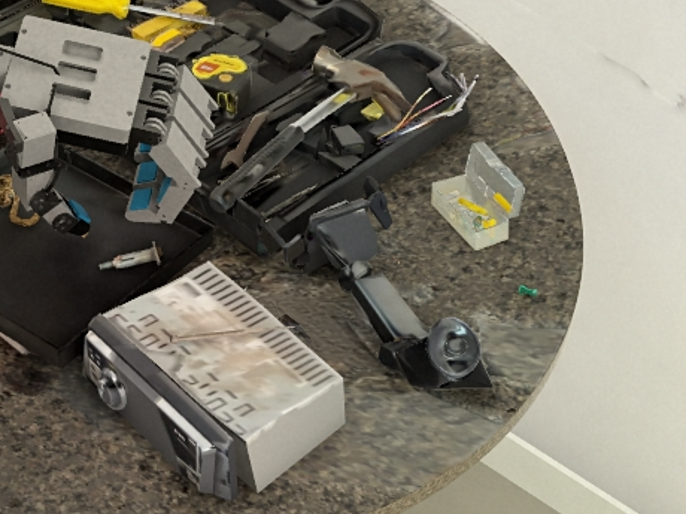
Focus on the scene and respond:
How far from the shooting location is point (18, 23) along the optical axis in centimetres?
219.8

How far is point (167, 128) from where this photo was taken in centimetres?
185.1

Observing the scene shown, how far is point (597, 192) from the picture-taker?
8.302 ft

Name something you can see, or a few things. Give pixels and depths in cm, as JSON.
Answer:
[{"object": "black phone mount", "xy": [410, 346], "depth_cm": 190.6}, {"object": "silver car radio", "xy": [214, 392], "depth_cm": 180.1}]

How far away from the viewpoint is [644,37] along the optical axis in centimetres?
237.5

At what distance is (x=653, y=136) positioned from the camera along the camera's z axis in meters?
2.43

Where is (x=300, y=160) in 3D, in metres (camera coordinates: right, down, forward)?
(-0.041, -0.094, 2.106)

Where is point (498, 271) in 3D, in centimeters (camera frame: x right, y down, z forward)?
(14.5, 1.4, 203.9)

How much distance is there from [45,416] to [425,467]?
32.5cm

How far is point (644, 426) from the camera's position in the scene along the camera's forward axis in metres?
2.66

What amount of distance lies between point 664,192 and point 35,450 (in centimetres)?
93.0

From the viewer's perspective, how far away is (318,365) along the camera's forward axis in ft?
6.04

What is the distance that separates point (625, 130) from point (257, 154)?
0.57 m

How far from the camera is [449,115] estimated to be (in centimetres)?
215.9
